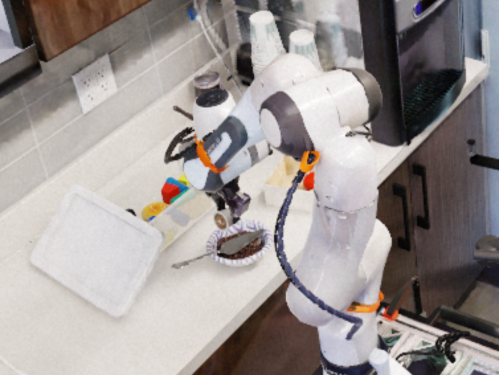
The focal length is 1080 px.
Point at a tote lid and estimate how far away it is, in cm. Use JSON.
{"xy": [84, 239], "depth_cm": 245.5}
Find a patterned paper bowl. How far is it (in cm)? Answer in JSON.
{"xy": [220, 236], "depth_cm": 250.1}
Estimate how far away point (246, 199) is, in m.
2.322
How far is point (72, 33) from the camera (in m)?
2.095
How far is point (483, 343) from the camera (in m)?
2.322
